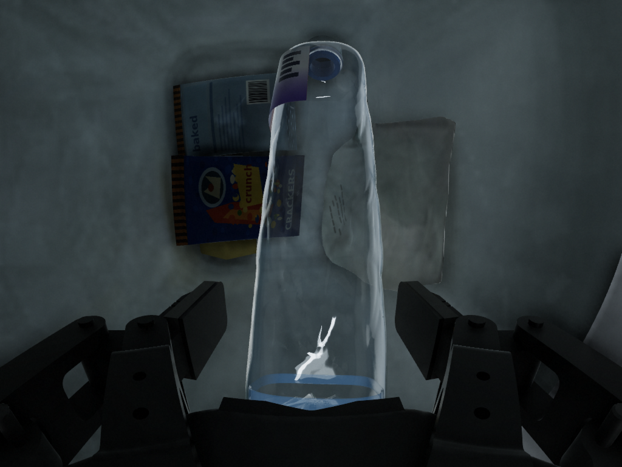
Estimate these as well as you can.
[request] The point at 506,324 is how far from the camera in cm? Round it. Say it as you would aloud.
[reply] Eight centimetres
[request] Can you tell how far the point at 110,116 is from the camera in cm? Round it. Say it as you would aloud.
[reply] Ten centimetres
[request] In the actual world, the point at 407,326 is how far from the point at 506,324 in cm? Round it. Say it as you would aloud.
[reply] Four centimetres
